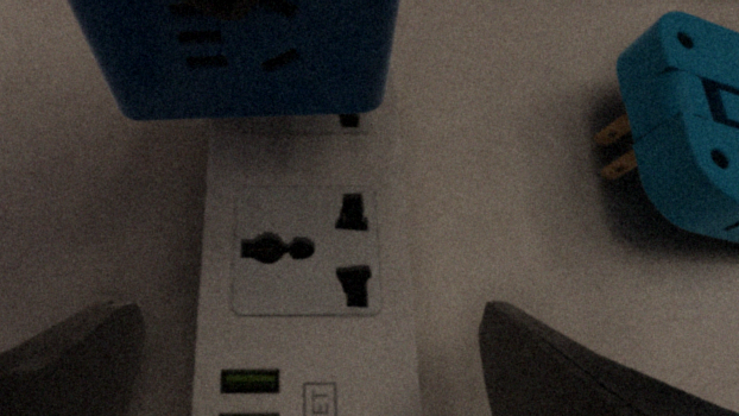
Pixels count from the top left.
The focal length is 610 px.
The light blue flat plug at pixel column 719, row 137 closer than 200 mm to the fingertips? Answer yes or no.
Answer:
yes
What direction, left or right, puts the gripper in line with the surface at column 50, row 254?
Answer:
left
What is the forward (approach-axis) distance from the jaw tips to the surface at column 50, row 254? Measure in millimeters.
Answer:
30
